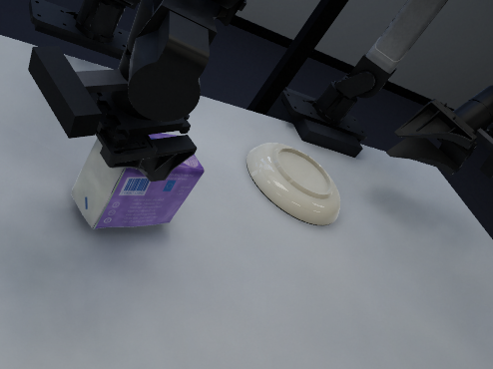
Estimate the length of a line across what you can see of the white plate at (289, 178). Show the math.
True size ~ 17.3 cm
Edge pixels: (258, 146), (334, 221)
Size in the image = sqrt((334 - 258)**2 + (221 - 146)**2) = 107 px
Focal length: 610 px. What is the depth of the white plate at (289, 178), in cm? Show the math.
Depth = focal length * true size / size in the image = 610 * 17.3 / 107 = 98.6 cm
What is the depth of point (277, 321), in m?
0.751
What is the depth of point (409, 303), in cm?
93.8
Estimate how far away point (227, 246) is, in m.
0.805
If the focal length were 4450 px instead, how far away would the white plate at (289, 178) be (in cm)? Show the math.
Depth = focal length * true size / size in the image = 4450 * 17.3 / 107 = 719.5 cm
